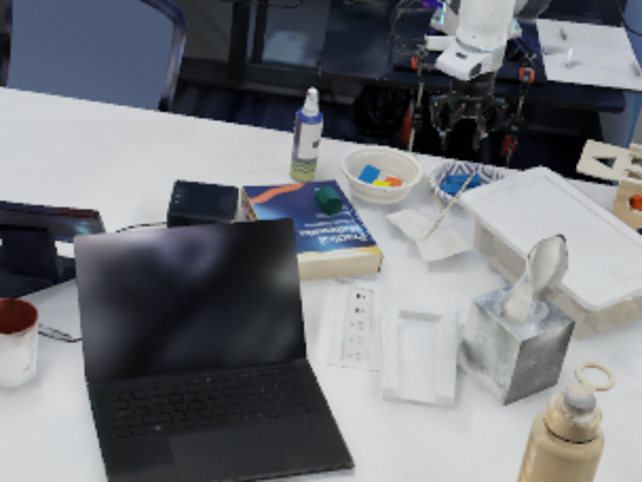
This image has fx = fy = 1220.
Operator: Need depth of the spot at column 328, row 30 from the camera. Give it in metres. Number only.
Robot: 2.6
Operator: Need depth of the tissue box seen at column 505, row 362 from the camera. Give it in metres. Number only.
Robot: 1.9
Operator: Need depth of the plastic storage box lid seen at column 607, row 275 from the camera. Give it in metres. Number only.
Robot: 2.0
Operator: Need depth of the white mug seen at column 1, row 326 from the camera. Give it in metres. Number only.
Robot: 1.8
